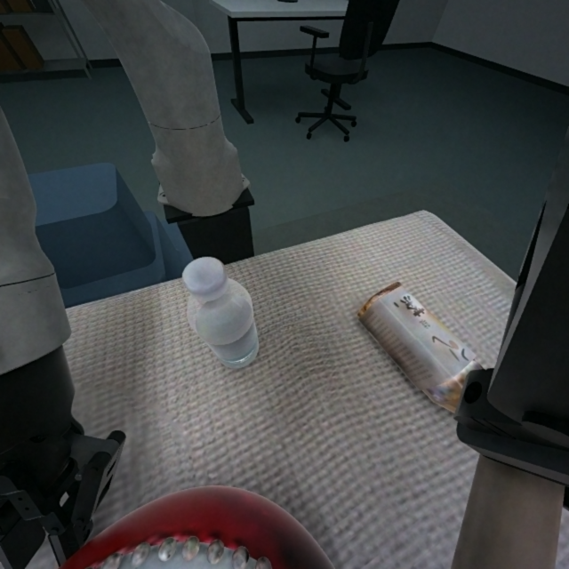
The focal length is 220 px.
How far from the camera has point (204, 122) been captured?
12.49 inches

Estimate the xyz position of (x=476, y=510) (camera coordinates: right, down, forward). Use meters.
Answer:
(0.049, 0.058, 0.056)

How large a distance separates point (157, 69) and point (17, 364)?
32.7 centimetres

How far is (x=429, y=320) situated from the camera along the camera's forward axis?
0.840 ft

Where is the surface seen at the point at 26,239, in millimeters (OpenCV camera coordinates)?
(-153, -27, 130)

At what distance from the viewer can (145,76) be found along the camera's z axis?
0.864 ft

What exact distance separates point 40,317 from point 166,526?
0.144m

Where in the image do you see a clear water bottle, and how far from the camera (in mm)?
(220, 316), 170 mm

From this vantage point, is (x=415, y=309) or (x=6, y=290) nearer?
(x=6, y=290)

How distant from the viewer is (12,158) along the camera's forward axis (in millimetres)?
122

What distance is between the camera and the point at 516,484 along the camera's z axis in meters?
0.054

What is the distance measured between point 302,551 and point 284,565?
0.020 m

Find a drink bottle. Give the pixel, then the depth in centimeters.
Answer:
(390,316), 25.8 centimeters

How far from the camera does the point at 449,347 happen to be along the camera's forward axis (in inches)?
9.39

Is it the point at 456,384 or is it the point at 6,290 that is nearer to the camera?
the point at 6,290

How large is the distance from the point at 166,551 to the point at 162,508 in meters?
0.037

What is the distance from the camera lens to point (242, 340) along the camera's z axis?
0.687 feet

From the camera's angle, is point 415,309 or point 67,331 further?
point 415,309

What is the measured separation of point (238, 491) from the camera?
0.549 ft
